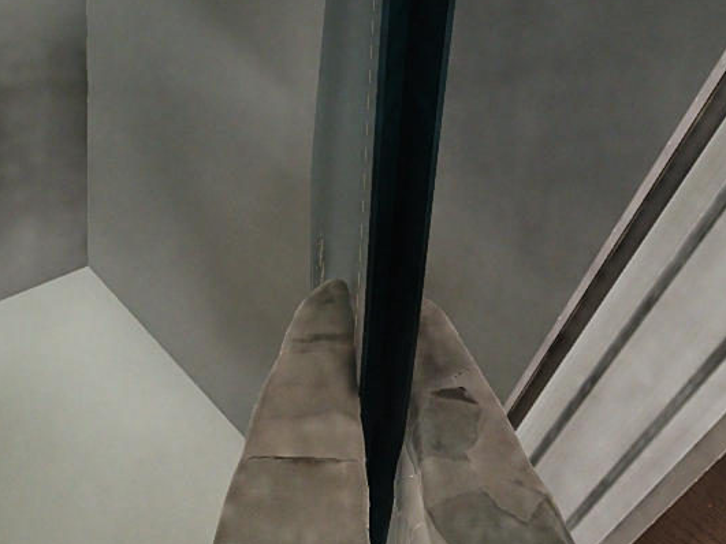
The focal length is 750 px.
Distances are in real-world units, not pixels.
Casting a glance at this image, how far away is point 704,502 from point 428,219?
48.0cm

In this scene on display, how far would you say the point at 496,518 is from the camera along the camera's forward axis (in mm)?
79

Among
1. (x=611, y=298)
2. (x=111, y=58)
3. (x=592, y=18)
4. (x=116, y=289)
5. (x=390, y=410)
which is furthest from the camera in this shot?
(x=116, y=289)

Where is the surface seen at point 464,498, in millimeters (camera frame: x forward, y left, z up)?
(82, -11, -25)

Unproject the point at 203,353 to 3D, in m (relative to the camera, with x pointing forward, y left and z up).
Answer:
(0.712, 0.154, -0.078)

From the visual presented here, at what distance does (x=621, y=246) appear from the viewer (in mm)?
391

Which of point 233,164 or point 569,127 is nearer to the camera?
point 569,127

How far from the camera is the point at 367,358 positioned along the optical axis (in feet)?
0.307

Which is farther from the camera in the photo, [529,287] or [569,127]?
[529,287]

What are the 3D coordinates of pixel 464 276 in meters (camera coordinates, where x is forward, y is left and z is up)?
(0.447, -0.060, -0.003)

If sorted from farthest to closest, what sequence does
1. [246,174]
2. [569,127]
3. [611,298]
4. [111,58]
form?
[111,58] > [246,174] > [611,298] > [569,127]

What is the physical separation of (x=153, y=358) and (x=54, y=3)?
0.348 metres

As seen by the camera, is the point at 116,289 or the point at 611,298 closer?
the point at 611,298

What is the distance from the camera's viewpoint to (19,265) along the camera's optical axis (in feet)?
2.466

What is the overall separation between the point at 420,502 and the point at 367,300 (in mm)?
24

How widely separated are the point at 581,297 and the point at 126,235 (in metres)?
0.478

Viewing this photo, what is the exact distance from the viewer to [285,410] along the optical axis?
0.301 feet

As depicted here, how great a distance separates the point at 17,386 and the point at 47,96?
0.272 m

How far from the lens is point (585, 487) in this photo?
1.487 feet

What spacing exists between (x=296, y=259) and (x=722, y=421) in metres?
0.298

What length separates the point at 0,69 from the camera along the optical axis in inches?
23.74

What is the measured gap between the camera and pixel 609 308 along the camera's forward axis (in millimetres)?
404

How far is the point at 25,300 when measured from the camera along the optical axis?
0.771m
